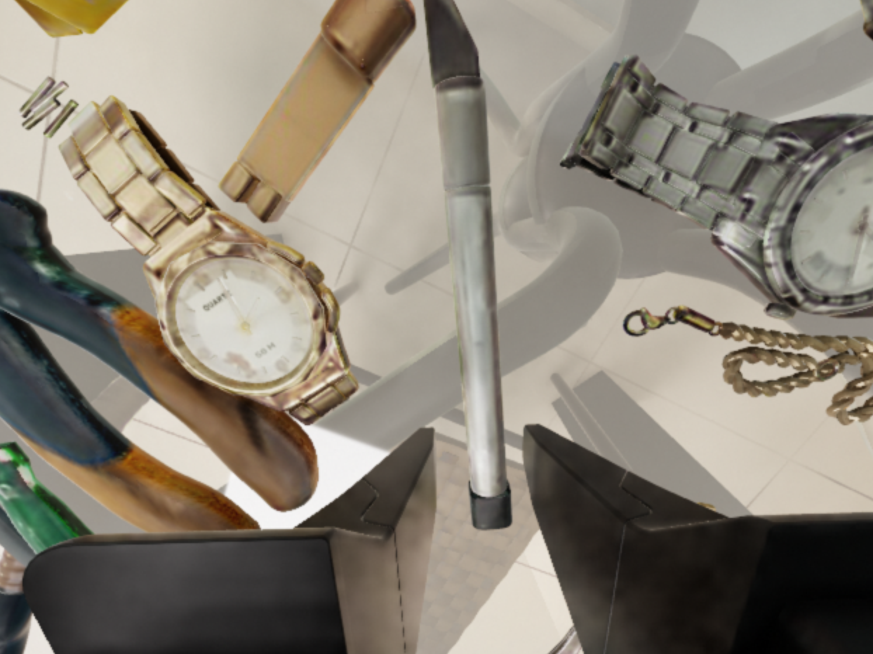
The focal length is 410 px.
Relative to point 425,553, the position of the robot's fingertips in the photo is higher.
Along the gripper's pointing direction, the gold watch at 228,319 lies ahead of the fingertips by 1.3 centimetres.
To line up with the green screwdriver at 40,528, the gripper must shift left.
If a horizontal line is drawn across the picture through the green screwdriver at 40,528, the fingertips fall above it.
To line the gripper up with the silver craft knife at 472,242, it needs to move 0.2 centimetres left.
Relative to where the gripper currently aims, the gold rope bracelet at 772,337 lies 9.2 centimetres right and 2.3 centimetres up.
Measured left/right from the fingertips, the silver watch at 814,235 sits 8.2 centimetres right.
